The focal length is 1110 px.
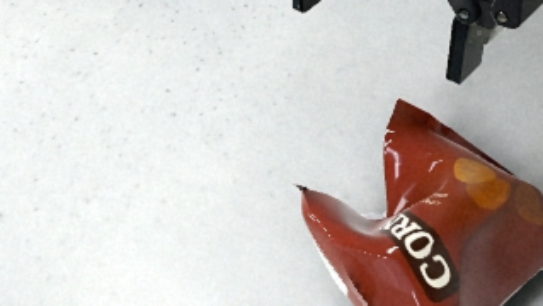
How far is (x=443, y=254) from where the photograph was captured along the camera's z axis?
0.56 metres

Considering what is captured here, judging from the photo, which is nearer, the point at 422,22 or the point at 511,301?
the point at 511,301

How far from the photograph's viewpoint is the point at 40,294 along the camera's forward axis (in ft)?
2.06

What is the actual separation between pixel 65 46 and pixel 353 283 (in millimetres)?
283

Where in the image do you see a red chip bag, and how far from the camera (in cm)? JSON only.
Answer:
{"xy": [434, 230], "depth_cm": 55.8}

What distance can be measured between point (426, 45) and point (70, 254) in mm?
267

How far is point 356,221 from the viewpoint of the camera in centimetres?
59.4

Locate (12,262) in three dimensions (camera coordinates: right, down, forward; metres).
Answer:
(-0.150, 0.064, 0.641)

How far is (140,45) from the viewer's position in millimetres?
738

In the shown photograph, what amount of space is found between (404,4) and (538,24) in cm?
8.8

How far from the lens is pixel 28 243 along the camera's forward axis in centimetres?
64.8

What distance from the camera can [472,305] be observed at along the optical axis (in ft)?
1.86

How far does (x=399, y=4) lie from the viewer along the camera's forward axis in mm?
749

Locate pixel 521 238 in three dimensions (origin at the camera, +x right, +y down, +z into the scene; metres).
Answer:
(0.130, 0.044, 0.587)

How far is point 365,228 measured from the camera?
23.40 inches

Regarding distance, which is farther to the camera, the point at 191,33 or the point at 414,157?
the point at 191,33

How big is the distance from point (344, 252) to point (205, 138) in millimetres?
157
